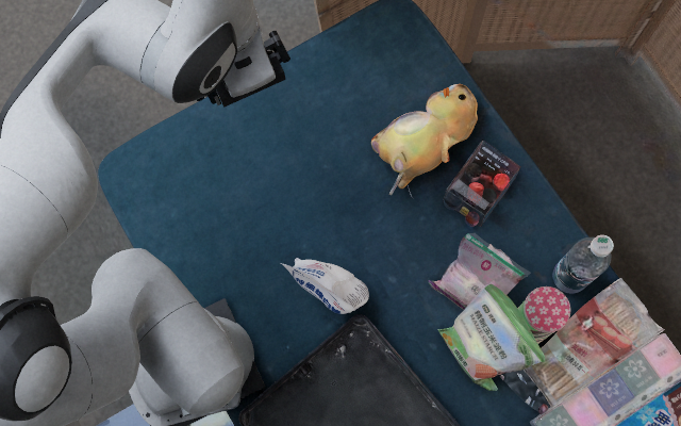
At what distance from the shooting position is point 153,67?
3.196 feet

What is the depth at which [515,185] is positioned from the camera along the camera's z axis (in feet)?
5.080

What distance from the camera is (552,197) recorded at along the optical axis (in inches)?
60.60

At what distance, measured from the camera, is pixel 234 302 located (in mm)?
1511

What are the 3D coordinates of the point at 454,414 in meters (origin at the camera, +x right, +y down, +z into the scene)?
(0.193, 0.341, 1.442)

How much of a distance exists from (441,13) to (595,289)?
0.895m

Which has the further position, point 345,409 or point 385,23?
point 385,23

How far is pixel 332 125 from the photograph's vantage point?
62.90 inches

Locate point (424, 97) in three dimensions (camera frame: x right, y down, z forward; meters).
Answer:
(0.157, -0.217, 1.604)

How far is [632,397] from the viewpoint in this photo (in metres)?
1.392

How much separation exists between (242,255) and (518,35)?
1.176 meters

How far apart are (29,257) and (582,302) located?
3.223 feet

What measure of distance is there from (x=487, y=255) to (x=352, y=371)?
30.6 cm

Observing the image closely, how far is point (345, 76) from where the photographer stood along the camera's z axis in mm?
1624

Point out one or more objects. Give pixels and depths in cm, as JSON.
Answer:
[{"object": "white sugar bag", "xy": [343, 292], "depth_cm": 139.1}, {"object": "yellow plush toy", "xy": [420, 138], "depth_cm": 146.8}]

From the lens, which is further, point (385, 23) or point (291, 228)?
point (385, 23)

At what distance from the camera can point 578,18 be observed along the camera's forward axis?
88.51 inches

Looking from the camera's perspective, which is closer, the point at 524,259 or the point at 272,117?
the point at 524,259
